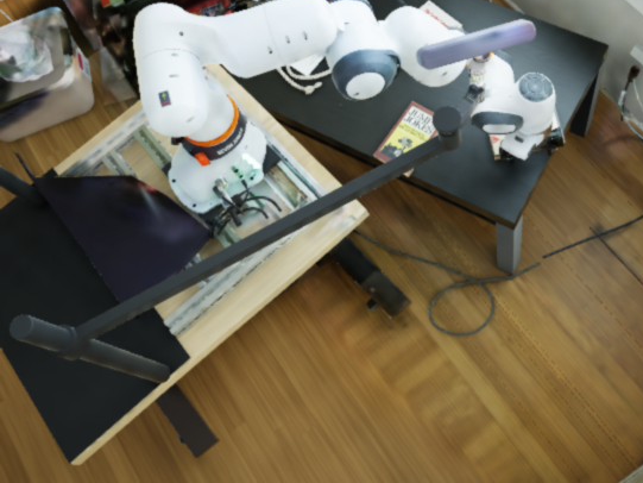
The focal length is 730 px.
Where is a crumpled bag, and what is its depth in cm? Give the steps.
Location: (18, 54)
Edge pixels: (26, 33), (26, 80)
Span in pixels = 80 - 33 = 47 px
True span ≈ 16.8 cm
Depth = focal length · true span / span in pixels = 730 · 16.8 / 47 = 260.9 cm
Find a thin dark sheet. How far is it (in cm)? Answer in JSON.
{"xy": [103, 213], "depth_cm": 155.6}
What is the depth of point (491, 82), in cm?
154.3
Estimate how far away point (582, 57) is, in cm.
188.8
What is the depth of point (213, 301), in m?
1.47
